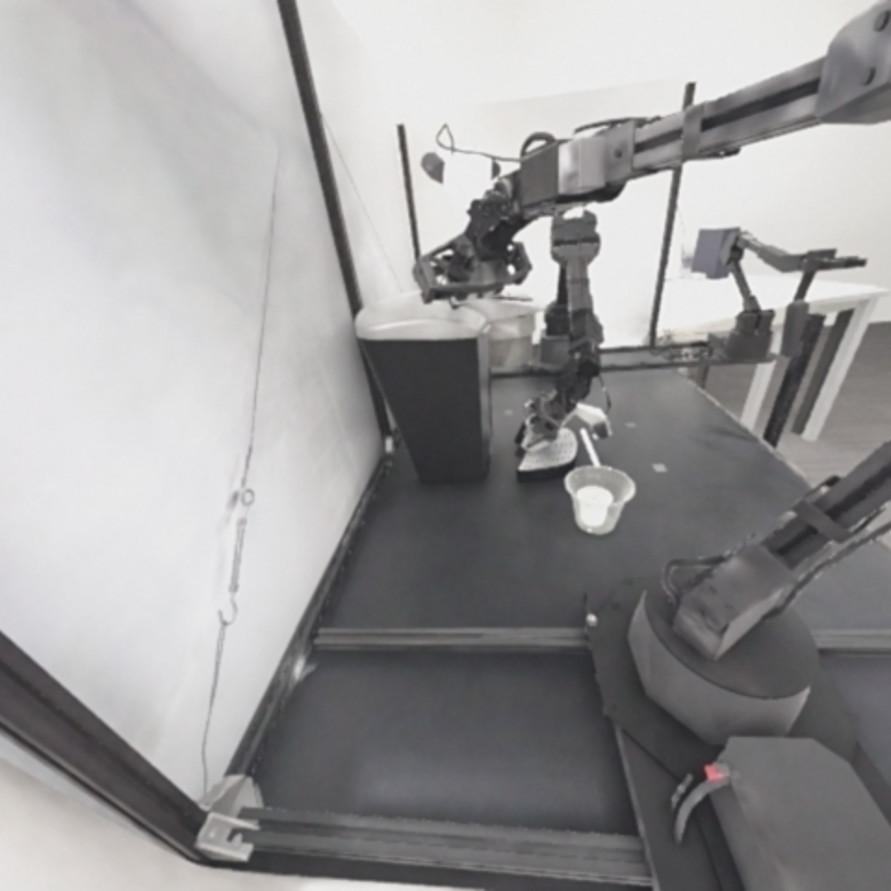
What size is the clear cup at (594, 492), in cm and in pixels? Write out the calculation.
True size ≈ 10.1 cm
Edge pixels: (577, 522), (611, 467)
Size in pixels = sqrt((611 - 577)^2 + (522 - 467)^2) = 65 px
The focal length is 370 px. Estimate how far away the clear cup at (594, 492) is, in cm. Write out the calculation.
Depth = focal length * true size / size in pixels = 370 * 10.1 / 65 = 57.5 cm
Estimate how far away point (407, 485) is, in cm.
71.0
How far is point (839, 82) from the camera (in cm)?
14.5
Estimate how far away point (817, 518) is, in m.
0.211
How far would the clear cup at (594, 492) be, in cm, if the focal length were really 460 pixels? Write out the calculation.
Depth = focal length * true size / size in pixels = 460 * 10.1 / 65 = 71.5 cm
